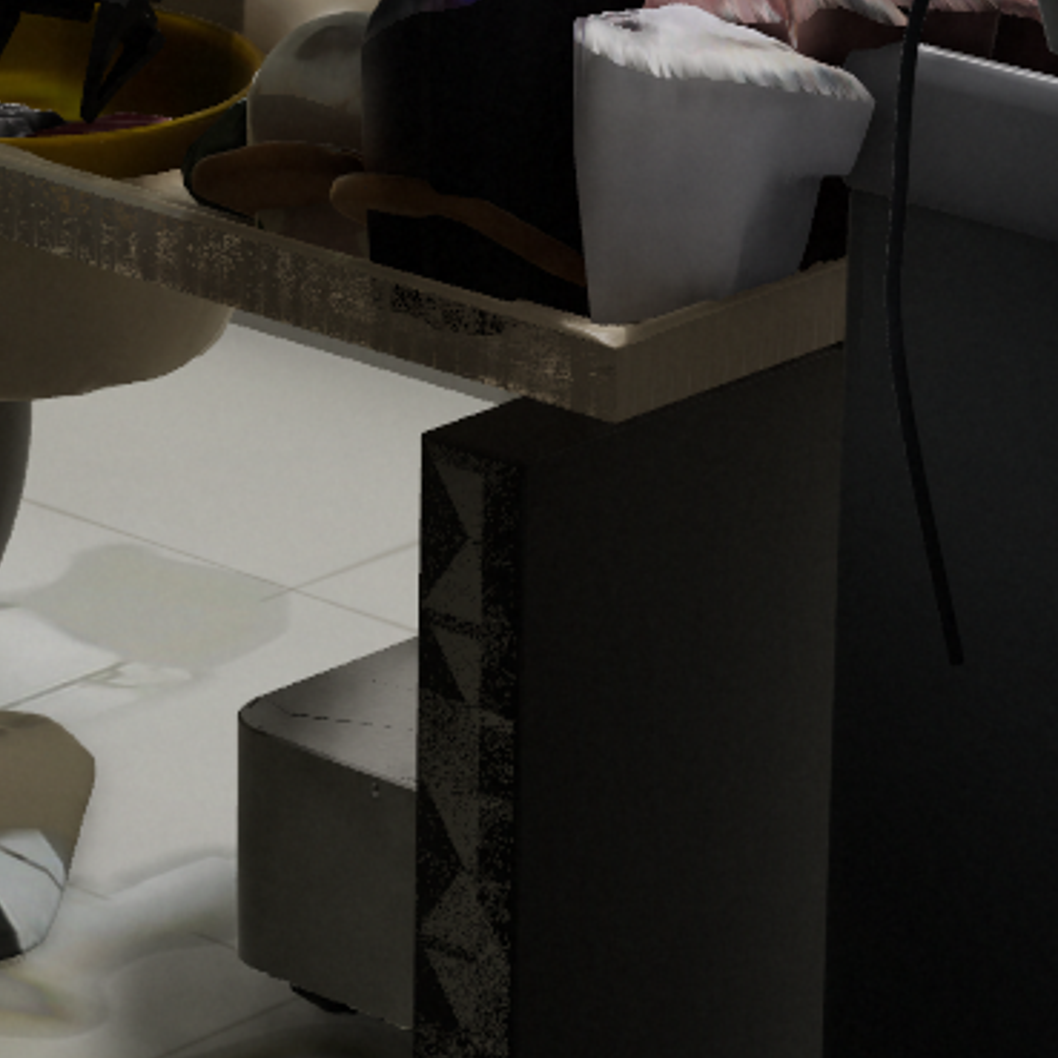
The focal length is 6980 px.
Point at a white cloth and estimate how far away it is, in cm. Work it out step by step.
Pixel: (692, 147)
Edge pixels: (576, 172), (860, 144)
Apparent size = √((860 - 576)² + (172 - 144)²) = 285 px
Actual size ≈ 16.4 cm
Distance from the camera = focal length · actual size / apparent size = 6980 · 16.4 / 285 = 401.7 cm
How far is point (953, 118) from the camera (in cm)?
386.2
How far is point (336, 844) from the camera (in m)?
5.03
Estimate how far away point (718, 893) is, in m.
4.14
